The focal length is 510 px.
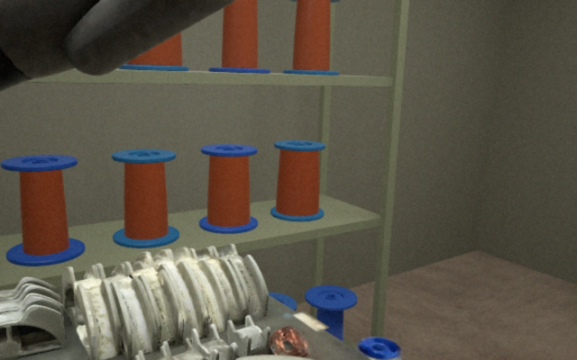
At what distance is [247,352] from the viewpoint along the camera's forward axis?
60.3cm

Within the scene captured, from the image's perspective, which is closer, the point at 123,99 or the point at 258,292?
the point at 258,292

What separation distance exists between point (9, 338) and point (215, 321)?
0.800 feet

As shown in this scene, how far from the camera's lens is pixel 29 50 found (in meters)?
0.26

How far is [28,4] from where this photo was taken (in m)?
0.25

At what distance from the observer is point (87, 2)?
0.832 feet

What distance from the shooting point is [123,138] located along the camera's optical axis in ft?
6.83

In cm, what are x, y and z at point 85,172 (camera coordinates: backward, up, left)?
(-201.9, 3.1, 81.0)

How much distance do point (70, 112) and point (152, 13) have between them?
1879 mm

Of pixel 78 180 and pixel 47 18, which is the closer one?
pixel 47 18

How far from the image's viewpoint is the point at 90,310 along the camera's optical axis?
1.971 ft

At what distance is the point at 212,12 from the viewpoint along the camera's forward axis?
0.808 ft

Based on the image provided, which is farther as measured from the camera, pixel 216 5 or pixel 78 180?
pixel 78 180

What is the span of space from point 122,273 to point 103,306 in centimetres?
7.2

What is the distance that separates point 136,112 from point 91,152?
0.24 m

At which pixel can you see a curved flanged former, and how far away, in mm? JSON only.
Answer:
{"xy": [144, 332], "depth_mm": 626}

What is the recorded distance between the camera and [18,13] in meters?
0.25

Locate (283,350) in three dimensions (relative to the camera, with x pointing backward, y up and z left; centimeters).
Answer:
(-60.4, -20.4, 0.6)
